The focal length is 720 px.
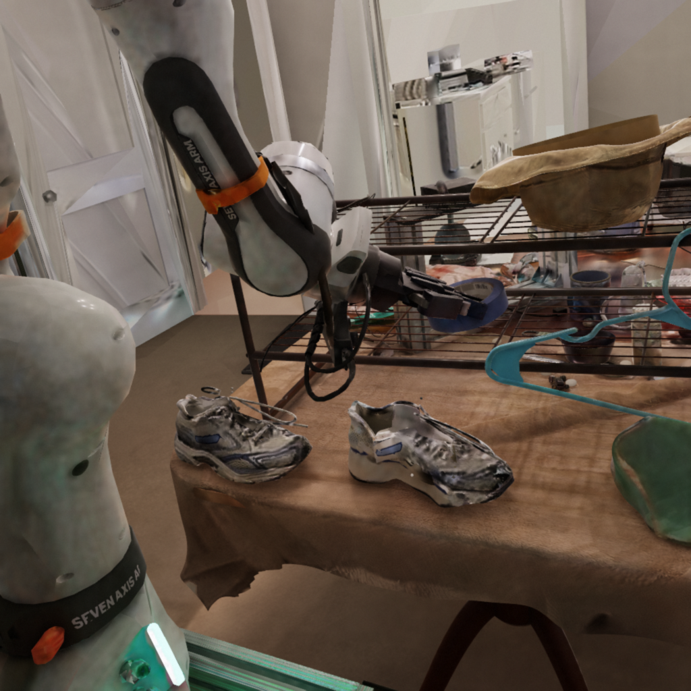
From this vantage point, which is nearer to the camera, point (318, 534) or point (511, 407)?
point (318, 534)

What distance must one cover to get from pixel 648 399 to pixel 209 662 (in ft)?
2.52

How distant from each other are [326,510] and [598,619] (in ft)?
1.21

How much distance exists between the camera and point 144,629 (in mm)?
597

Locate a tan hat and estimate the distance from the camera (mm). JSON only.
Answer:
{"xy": [576, 200], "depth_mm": 890}

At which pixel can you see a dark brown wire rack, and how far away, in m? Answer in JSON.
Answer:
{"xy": [563, 244], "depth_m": 0.902}

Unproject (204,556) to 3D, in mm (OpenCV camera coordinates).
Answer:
(-230, 345, 1184)

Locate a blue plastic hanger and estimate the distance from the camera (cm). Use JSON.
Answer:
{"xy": [505, 360], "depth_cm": 84.3}

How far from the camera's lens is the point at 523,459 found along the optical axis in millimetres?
1037

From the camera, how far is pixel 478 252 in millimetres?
951

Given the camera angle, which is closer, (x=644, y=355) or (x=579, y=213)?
(x=579, y=213)

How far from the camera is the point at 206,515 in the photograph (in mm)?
1144

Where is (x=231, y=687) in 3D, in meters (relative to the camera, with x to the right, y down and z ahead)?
(-0.104, 0.314, 0.664)

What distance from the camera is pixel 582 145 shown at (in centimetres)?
85.9

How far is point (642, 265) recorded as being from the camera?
1.34 meters

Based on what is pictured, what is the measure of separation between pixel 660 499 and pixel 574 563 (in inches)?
5.24

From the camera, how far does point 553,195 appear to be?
911mm

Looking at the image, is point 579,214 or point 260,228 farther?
point 579,214

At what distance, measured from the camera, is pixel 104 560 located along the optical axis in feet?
1.88

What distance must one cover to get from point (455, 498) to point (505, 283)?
0.76 m
